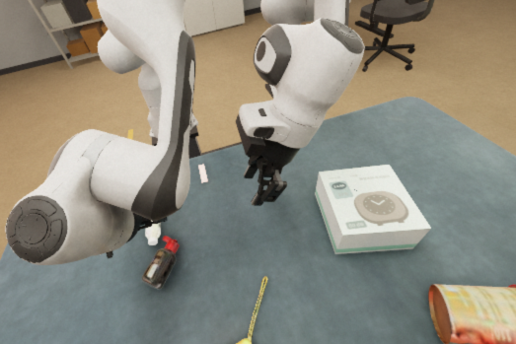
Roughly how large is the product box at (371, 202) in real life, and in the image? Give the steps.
Actual size ≈ 18.5 cm
Edge pixels: (368, 166), (377, 251)
Size in pixels = √((377 − 368)² + (251 − 166)²) = 85 px
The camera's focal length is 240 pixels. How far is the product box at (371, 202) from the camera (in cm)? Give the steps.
Depth = focal length × actual size ÷ size in pixels = 240 × 18.5 ÷ 85 = 52.2 cm
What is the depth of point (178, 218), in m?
0.660
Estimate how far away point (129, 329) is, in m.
0.492
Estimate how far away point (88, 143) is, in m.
0.320
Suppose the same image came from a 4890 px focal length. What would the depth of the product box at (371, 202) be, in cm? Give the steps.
Depth = focal length × actual size ÷ size in pixels = 4890 × 18.5 ÷ 85 = 1064.3 cm
